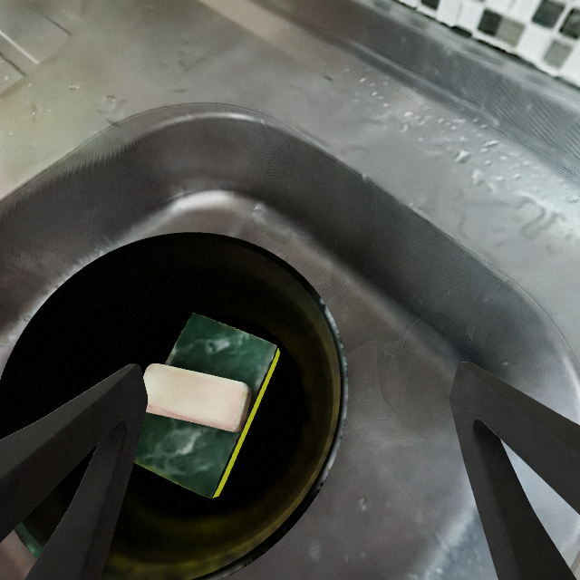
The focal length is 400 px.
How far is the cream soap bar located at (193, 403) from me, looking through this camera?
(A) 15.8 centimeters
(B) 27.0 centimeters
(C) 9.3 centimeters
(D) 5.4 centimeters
B
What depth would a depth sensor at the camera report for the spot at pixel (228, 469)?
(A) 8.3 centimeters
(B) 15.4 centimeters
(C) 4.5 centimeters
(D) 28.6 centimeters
D
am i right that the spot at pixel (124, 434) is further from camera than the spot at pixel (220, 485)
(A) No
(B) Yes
A
